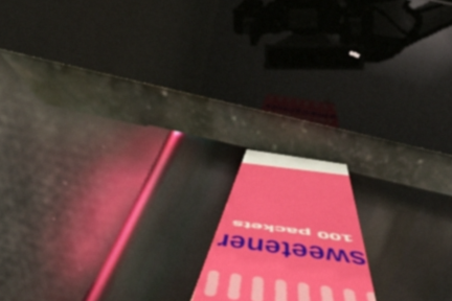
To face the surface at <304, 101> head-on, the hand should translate 17 mm to the right and 28 mm up.
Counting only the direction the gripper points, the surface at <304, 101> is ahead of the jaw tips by 199 mm.
